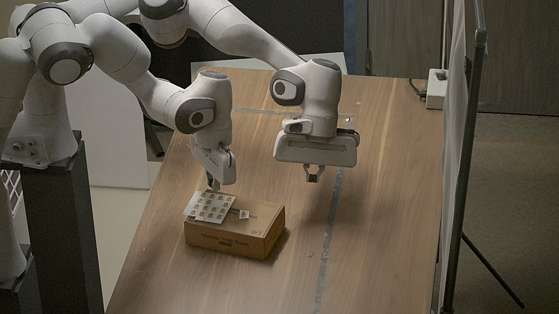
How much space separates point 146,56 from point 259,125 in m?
0.791

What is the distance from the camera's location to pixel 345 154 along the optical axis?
3.773 metres

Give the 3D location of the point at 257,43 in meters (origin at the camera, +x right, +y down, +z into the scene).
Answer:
(-0.055, -0.281, 3.881)

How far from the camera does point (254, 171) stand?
13.251 ft

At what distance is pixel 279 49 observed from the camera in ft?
12.767

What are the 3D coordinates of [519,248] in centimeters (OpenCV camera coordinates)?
(78.8, 30.1, 515.0)

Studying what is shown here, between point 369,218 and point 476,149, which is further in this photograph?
point 476,149

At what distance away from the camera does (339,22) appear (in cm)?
564.9

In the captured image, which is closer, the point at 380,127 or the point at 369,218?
the point at 369,218

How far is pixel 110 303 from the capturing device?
361.7cm

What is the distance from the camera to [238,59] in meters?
5.618

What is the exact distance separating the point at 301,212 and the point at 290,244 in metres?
0.133

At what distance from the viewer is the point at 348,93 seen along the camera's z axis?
433.7 centimetres

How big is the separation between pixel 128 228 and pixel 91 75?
0.531m

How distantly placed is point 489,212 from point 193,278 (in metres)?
1.876

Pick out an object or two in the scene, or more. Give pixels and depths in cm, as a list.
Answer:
- postage stamp sheet (213, 206): 378.9 cm
- cardboard packing box (270, 215): 375.9 cm

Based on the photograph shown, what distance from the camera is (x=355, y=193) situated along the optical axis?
3.945 metres

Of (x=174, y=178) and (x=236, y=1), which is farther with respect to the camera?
(x=236, y=1)
